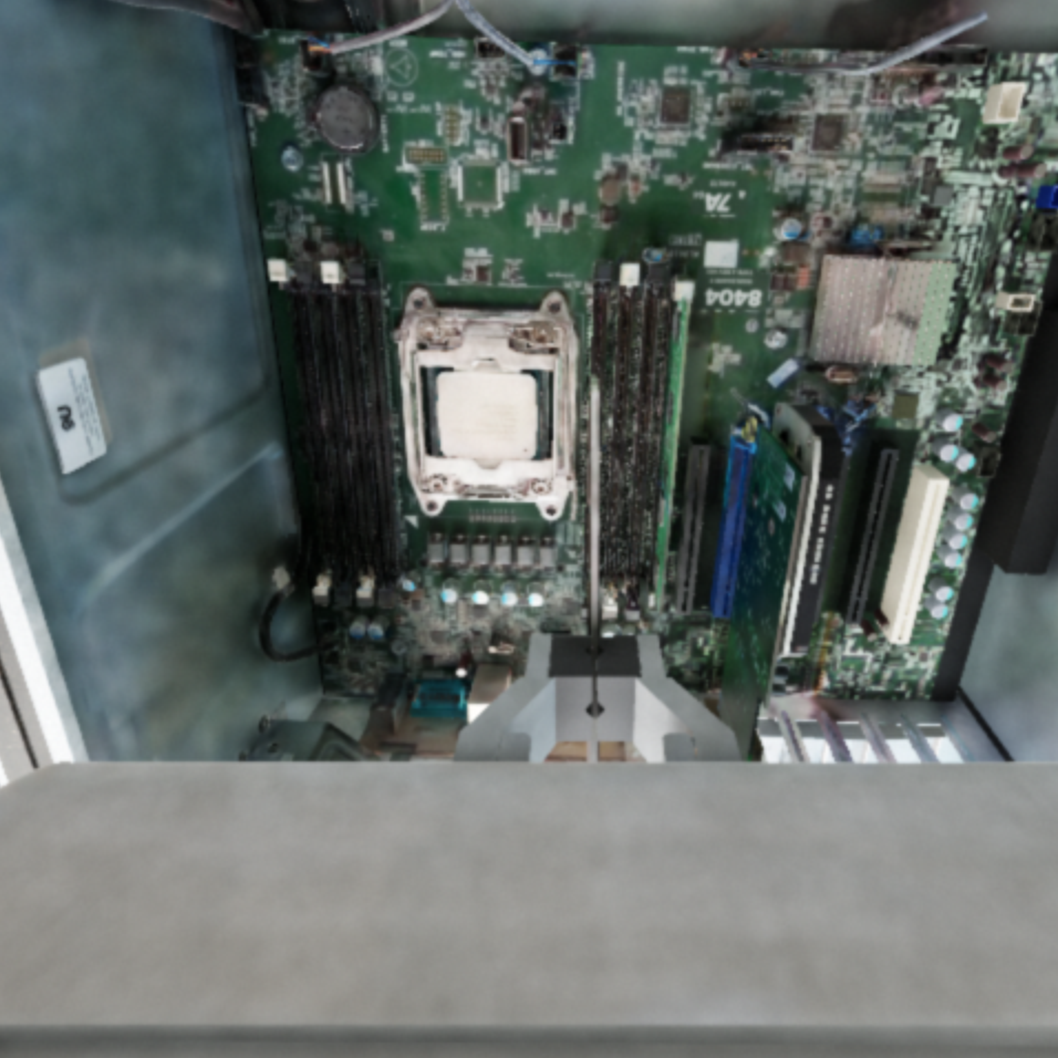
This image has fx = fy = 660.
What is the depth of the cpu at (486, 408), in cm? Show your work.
Real size ≈ 4.9 cm
Edge pixels: (486, 359), (486, 466)
Size in the image = 466 - 359 = 107 px
Distance from the camera = focal length · real size / size in the image = 660 · 4.9 / 107 = 30.2 cm
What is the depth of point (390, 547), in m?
0.310
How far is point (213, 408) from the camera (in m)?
0.243
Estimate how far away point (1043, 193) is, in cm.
25.0
